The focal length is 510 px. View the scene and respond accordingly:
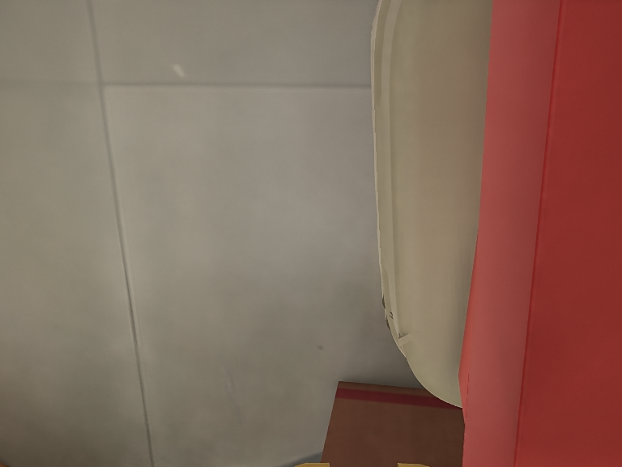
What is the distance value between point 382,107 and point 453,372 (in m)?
0.122

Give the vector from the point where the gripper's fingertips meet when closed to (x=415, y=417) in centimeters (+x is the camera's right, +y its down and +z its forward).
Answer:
(10.1, 14.9, 43.9)

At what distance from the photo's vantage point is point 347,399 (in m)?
0.557

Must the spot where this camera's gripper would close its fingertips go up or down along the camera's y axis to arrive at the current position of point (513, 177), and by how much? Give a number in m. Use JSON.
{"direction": "up", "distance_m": 0.053}

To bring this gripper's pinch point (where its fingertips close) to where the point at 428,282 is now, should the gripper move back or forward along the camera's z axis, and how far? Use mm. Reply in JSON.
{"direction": "forward", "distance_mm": 128}

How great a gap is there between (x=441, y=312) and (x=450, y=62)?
0.103m

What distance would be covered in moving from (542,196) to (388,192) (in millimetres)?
146

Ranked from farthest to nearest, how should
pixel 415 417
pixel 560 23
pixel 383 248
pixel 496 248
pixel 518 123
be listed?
pixel 415 417, pixel 383 248, pixel 496 248, pixel 518 123, pixel 560 23

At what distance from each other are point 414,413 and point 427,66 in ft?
1.416

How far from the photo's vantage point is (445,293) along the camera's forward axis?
215mm

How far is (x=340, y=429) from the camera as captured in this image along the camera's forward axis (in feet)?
1.682

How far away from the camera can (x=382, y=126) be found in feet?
0.747

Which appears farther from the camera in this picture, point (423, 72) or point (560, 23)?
point (423, 72)

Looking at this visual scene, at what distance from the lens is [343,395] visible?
56.4 cm

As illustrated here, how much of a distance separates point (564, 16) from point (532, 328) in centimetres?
5.0

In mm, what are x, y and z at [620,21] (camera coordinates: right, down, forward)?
(43, -29, 68)

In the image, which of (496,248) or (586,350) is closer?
(586,350)

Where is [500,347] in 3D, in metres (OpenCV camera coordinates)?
(0.042, 0.025, 0.110)

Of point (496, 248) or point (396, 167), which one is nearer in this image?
point (496, 248)

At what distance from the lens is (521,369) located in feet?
0.299

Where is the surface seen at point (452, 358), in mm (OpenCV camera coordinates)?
(63, 56, 224)

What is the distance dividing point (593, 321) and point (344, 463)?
0.433 meters

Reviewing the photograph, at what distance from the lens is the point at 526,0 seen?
0.087 metres

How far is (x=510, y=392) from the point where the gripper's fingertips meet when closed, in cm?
3.5

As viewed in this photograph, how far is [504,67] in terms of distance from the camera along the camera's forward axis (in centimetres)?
10.6

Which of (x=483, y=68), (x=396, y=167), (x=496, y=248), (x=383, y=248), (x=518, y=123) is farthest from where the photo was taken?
(x=383, y=248)

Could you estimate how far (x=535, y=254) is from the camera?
0.270ft
